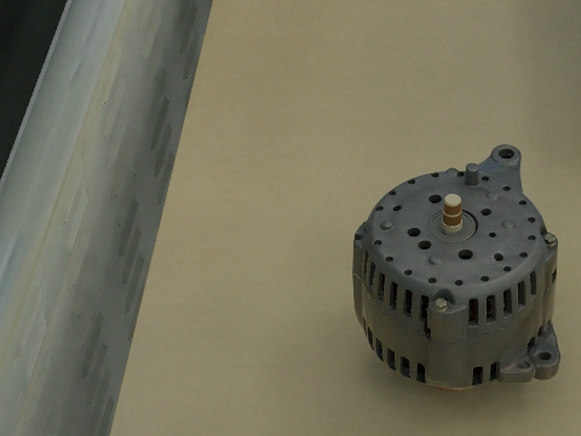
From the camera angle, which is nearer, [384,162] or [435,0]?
[384,162]

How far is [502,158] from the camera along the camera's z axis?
1.67 metres

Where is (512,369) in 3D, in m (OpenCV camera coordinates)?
(0.159, 0.109, 1.610)

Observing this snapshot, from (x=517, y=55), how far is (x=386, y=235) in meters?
0.41

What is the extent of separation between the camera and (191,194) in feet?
6.04

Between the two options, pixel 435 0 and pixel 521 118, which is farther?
pixel 435 0

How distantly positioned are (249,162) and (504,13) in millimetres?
293

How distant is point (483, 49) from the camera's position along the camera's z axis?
6.445ft

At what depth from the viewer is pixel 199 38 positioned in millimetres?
2261

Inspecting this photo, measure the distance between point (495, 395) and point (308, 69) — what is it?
408 millimetres

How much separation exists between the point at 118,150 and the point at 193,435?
0.36 metres

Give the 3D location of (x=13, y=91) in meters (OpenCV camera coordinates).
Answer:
(-0.234, -0.107, 1.912)

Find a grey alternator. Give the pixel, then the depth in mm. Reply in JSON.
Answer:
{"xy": [528, 343], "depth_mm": 1629}

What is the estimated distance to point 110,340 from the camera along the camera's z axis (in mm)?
1983

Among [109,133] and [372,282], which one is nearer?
[372,282]

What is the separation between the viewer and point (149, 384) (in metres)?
1.69

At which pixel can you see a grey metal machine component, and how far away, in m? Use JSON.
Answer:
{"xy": [511, 218], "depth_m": 1.601}

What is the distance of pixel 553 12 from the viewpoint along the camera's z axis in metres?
2.00

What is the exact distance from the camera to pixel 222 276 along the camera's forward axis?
5.802 ft
